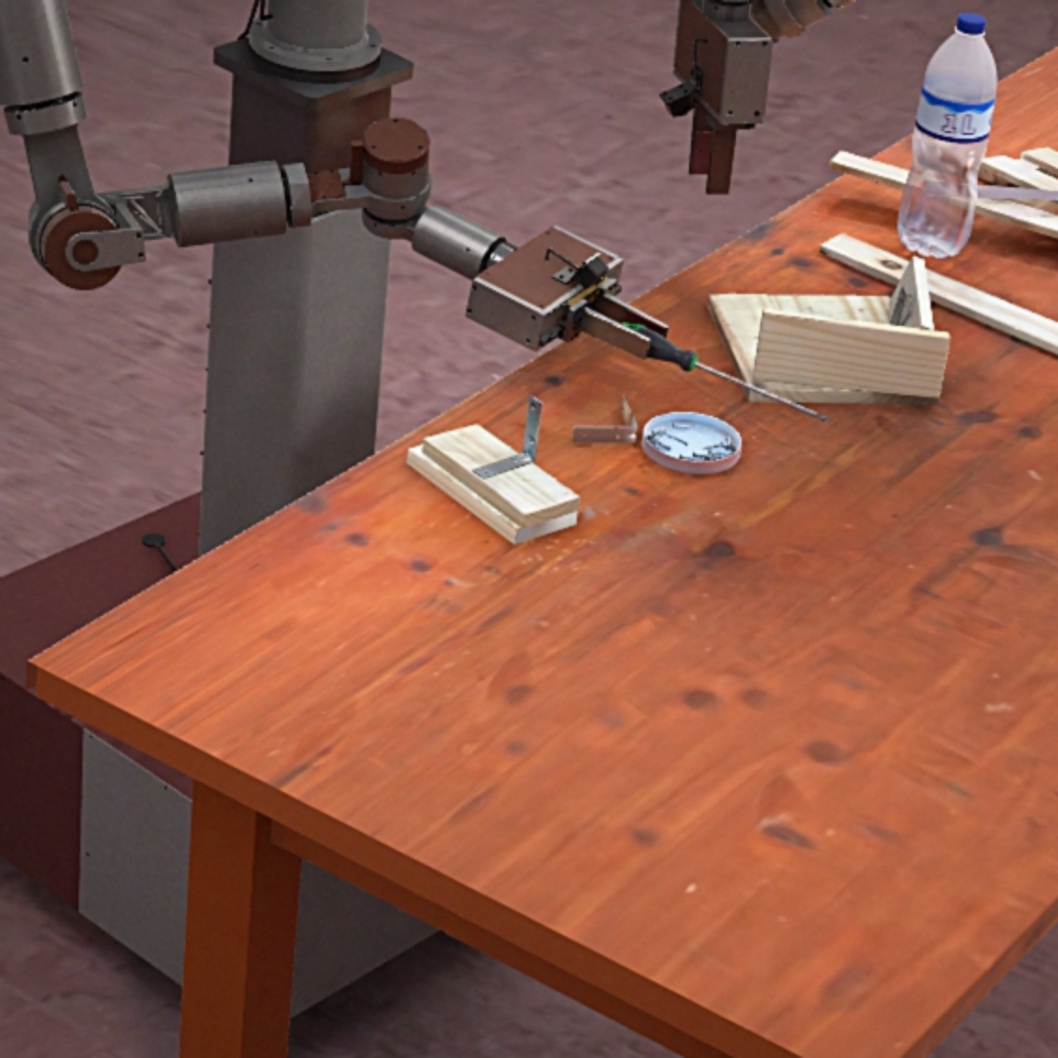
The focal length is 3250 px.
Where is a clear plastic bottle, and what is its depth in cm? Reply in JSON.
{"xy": [944, 188], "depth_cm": 350.3}
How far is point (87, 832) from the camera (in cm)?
358.2
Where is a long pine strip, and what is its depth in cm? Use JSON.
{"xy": [1013, 214], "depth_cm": 358.2}
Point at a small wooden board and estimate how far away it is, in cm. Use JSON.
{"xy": [420, 461], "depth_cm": 303.8}
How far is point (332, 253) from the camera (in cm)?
337.3
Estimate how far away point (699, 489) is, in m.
3.077
